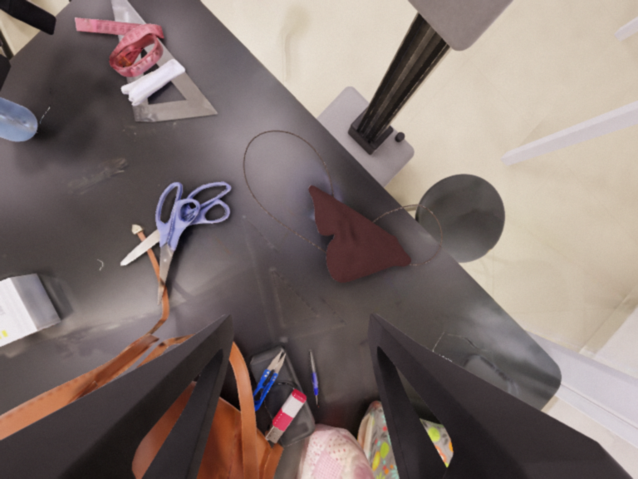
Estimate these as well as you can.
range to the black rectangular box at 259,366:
35.1 cm
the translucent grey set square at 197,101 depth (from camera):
35.7 cm
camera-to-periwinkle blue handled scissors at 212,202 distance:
35.4 cm
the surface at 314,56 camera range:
127.6 cm
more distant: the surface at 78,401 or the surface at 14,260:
the surface at 14,260
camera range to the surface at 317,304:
38.4 cm
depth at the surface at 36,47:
34.1 cm
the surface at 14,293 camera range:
31.8 cm
